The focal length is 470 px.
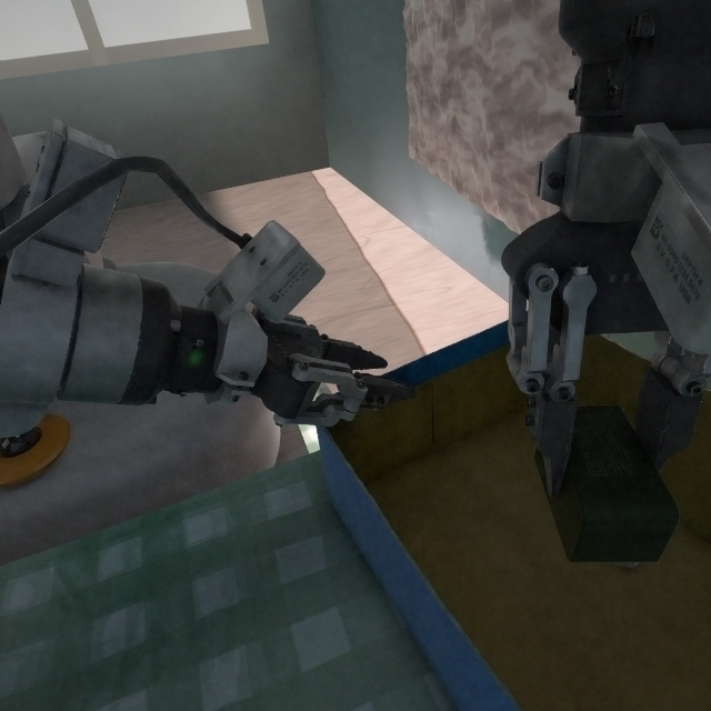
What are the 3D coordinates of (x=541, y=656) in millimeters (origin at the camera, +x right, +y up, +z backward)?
(119, -193, -303)

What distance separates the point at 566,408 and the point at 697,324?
8.9 centimetres

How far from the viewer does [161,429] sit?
52.2 centimetres

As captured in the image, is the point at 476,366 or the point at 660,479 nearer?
the point at 660,479

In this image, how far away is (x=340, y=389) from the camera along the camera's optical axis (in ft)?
0.94

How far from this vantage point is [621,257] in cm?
16.2

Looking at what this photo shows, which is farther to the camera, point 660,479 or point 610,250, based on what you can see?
point 660,479

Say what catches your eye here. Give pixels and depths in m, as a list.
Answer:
- black charger (624, 514): 0.189 m

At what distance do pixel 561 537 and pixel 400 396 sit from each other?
149mm

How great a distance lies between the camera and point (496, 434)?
17.78 inches

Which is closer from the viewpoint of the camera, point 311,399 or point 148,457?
point 311,399

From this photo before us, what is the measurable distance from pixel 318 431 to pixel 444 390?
121 millimetres

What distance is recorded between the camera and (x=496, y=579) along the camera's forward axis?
0.34m

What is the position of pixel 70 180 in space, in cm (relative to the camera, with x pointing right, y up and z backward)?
(-11.3, 6.9, -18.7)

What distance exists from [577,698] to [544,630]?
0.04 m

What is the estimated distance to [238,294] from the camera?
0.25 metres

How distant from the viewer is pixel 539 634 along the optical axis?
31.2 cm

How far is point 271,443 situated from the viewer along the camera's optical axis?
68.2cm
